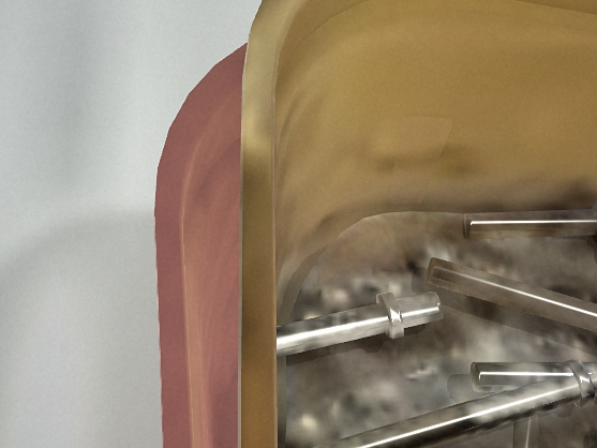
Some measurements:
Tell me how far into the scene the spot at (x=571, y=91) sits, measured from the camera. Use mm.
159 millimetres
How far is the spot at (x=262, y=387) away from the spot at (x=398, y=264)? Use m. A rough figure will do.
0.07 metres
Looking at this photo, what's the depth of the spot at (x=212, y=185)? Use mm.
151 millimetres
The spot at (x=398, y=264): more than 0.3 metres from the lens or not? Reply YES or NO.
NO
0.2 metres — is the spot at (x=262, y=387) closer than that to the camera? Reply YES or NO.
YES
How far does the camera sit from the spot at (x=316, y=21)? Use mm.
135 millimetres
